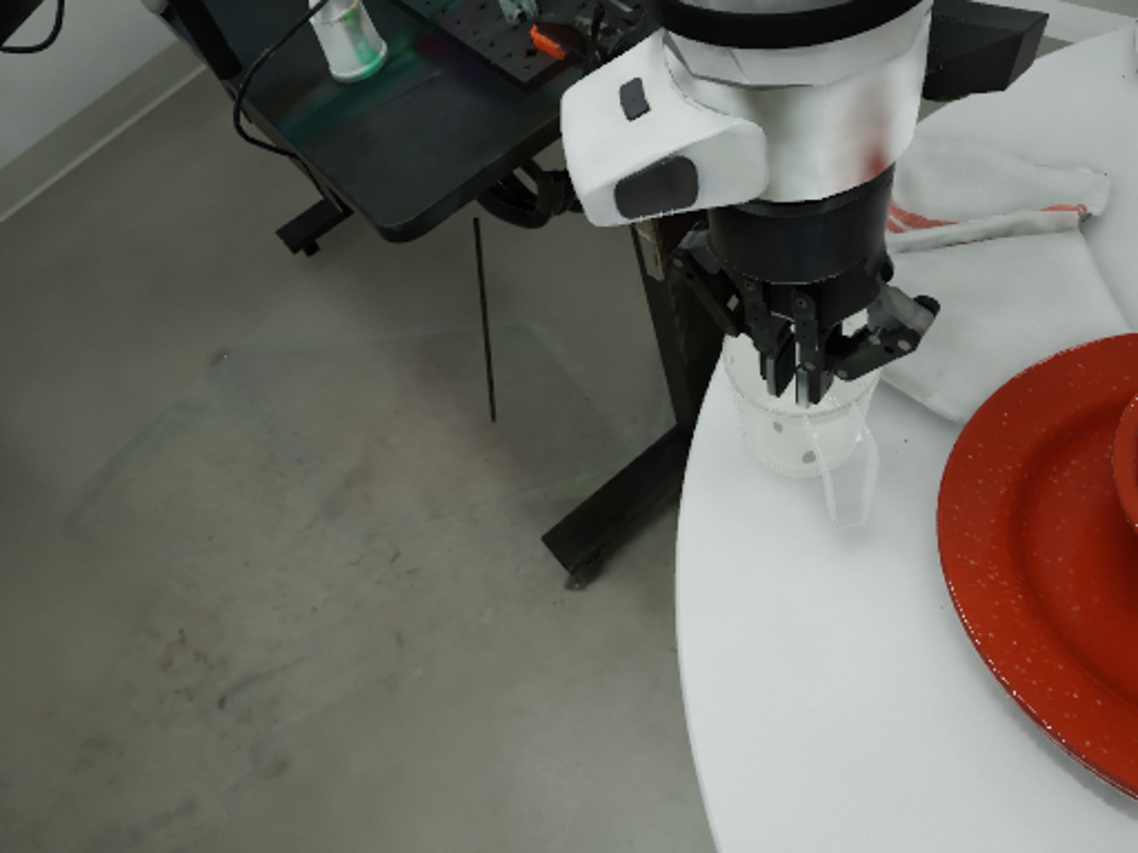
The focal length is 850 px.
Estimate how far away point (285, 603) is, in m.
1.390
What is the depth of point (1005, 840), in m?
0.385
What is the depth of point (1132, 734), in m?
0.372
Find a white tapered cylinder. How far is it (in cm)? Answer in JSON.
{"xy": [356, 58], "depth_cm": 70.2}
